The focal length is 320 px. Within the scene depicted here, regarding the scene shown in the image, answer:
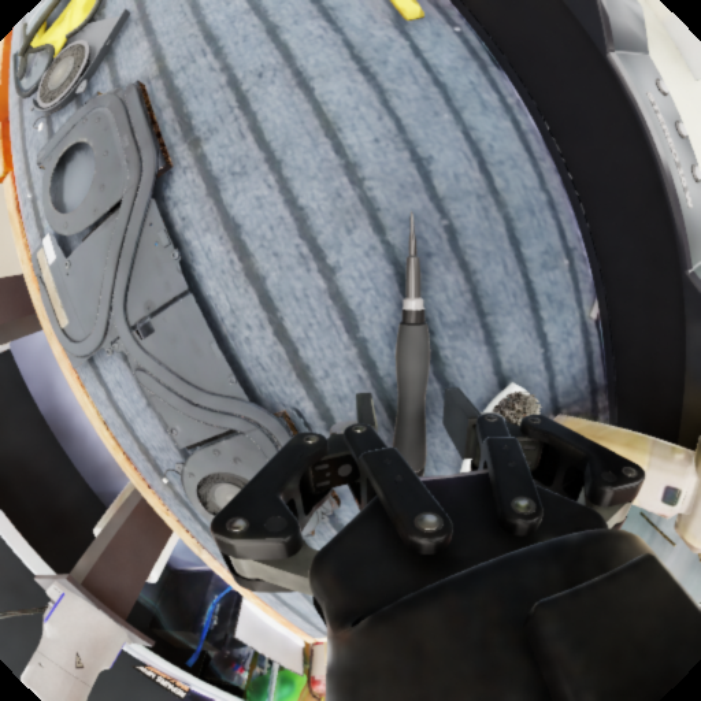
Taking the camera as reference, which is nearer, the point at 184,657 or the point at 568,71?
the point at 568,71

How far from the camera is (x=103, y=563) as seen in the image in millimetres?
388

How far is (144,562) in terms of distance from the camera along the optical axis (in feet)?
1.569

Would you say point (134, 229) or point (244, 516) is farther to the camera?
point (134, 229)

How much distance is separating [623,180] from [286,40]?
19.6 centimetres

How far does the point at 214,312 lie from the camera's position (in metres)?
0.170

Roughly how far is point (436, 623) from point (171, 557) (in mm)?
1785

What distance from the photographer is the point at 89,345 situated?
6.39 inches

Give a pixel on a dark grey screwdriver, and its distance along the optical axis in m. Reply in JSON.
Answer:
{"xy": [411, 427], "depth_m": 0.169}

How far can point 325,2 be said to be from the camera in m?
0.113

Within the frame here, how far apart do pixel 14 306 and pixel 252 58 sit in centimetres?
74.6

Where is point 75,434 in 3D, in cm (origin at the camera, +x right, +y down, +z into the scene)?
(-119.3, 36.6, 100.6)

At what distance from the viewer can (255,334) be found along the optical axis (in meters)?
0.173

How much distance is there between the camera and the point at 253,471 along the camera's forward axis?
18.7cm

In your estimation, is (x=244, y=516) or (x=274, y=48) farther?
(x=274, y=48)

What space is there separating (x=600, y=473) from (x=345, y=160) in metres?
0.176

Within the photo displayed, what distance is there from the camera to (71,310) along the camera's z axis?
157 millimetres

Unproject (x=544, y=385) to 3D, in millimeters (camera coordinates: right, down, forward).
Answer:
(126, 23, 182)
